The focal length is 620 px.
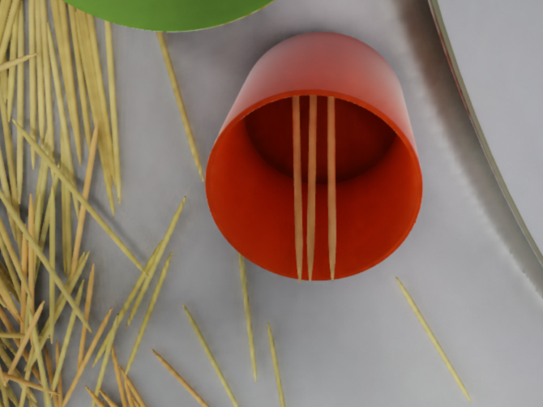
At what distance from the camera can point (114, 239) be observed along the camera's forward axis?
186 mm

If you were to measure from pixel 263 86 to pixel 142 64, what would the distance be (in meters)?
0.054

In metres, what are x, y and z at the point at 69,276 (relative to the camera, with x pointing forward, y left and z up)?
(0.204, 0.067, -0.024)

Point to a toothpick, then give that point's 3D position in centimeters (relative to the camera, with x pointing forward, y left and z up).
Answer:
(460,385), at (20.9, -6.5, -6.2)

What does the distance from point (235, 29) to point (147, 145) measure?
0.043 metres

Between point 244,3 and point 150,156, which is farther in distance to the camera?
point 150,156

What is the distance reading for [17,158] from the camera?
0.181 metres

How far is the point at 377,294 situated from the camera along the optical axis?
19.6 cm

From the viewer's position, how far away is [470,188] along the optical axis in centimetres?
17.4

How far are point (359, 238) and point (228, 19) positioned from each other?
3.20 inches

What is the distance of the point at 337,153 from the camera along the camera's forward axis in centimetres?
17.0

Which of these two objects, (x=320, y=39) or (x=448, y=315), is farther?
(x=448, y=315)

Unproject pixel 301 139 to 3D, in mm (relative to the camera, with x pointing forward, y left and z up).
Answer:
(169, -8, 17)

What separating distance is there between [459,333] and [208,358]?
87mm

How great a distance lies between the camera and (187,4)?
0.243 feet

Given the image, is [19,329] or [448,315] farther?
[19,329]

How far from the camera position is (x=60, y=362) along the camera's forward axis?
0.220 m

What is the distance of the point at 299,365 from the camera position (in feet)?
0.708
